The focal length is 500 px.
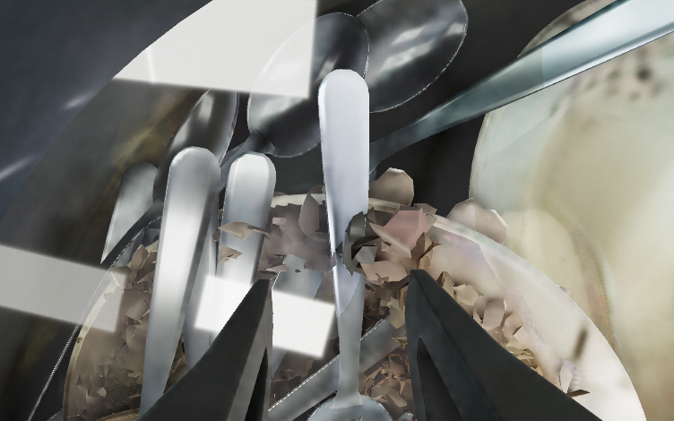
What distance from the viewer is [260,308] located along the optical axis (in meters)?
0.10

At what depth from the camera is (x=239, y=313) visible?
94mm

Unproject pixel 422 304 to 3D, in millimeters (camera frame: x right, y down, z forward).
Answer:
(17, 18, 99)

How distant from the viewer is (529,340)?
15.8 centimetres

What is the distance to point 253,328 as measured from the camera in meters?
0.09

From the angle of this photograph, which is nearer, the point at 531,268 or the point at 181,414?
the point at 181,414

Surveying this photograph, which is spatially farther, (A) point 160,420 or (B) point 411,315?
(B) point 411,315

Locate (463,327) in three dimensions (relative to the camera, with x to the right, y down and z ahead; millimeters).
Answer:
(21, 20, 85)

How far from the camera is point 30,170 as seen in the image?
0.15 metres

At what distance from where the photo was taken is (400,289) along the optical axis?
0.531ft

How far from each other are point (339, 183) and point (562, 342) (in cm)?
8.6

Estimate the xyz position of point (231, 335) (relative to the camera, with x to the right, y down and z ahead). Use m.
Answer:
(-0.018, 0.022, 0.086)

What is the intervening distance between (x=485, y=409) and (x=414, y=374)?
40 millimetres

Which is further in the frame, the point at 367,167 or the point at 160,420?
the point at 367,167

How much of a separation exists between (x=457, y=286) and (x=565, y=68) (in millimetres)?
72

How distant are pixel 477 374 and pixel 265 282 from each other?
52 mm

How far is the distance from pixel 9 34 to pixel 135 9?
0.03 m

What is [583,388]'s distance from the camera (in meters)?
0.16

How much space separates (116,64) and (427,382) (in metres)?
0.12

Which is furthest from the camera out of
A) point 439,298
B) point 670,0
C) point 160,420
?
point 670,0

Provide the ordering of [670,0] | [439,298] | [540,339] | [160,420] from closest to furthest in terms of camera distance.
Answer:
1. [160,420]
2. [439,298]
3. [670,0]
4. [540,339]

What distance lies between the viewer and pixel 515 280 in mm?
157

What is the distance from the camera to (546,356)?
16.1cm
